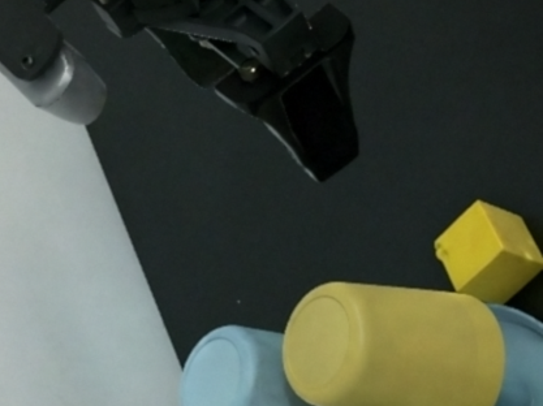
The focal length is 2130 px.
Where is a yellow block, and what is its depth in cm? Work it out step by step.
Location: (498, 242)
Endpoints: (457, 220), (519, 288)
Size in pixels = √((519 − 457)² + (288 − 220)²) = 92 px
Real size ≈ 4.7 cm
Depth = focal length × real size ÷ size in pixels = 2130 × 4.7 ÷ 92 = 108.8 cm
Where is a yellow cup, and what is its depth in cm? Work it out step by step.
Location: (387, 365)
Endpoints: (282, 347), (503, 376)
Size in pixels = √((503 − 282)² + (376 − 347)²) = 223 px
Real size ≈ 10.3 cm
Depth = focal length × real size ÷ size in pixels = 2130 × 10.3 ÷ 223 = 98.4 cm
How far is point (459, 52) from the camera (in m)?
1.135
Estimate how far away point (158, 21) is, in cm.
81.5
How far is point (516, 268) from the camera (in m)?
1.051
